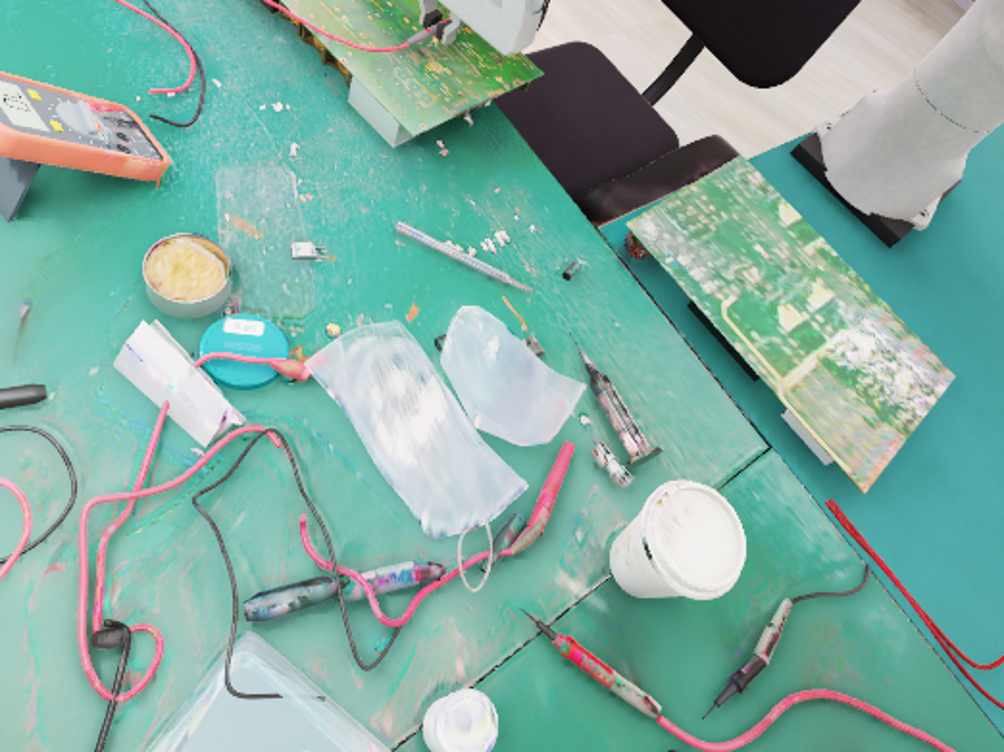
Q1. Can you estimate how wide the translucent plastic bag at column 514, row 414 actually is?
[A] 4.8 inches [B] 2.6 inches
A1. A

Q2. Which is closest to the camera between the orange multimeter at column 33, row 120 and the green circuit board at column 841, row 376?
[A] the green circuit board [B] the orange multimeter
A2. B

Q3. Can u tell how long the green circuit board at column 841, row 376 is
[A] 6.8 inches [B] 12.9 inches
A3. B

